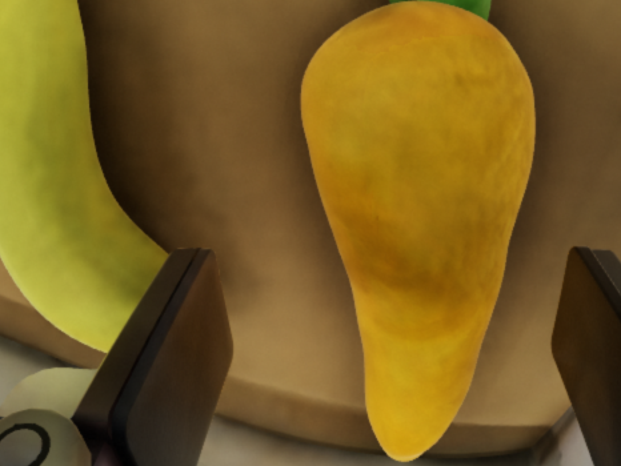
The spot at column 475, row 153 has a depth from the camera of 3.0 inches.
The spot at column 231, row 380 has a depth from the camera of 5.5 inches.
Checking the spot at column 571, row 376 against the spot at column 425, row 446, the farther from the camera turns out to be the spot at column 425, row 446.
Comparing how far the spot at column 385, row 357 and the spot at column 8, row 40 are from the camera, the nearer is the spot at column 8, row 40.
